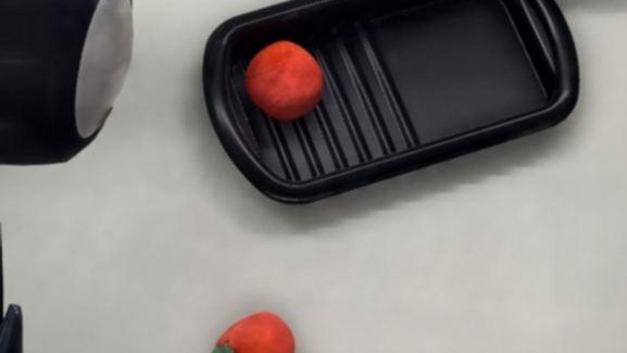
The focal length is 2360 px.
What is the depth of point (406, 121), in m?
1.64
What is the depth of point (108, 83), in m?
0.97
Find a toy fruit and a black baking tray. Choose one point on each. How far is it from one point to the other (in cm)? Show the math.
Toy fruit: pixel (284, 85), depth ≈ 160.2 cm
Black baking tray: pixel (473, 40), depth ≈ 167.8 cm
Gap in the image plane ≈ 13.6 cm
Depth gap = 167.8 − 160.2 = 7.6 cm
Total distance = √(gap in the image plane² + depth gap²) = √(13.6² + 7.6²) = 15.6 cm
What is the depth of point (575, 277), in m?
1.59
